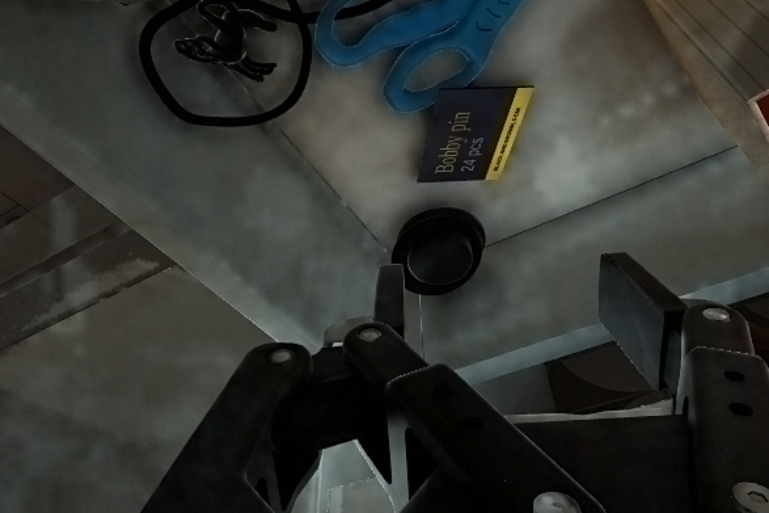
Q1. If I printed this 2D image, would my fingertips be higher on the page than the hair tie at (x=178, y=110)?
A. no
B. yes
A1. A.

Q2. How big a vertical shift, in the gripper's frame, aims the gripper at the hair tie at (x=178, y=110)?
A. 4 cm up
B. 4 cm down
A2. A.

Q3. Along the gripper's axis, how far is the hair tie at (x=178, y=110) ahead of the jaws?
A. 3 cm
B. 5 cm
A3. B.

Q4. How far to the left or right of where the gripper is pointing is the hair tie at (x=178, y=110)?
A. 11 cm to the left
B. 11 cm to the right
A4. A.

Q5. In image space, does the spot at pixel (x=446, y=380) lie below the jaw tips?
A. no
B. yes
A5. B.

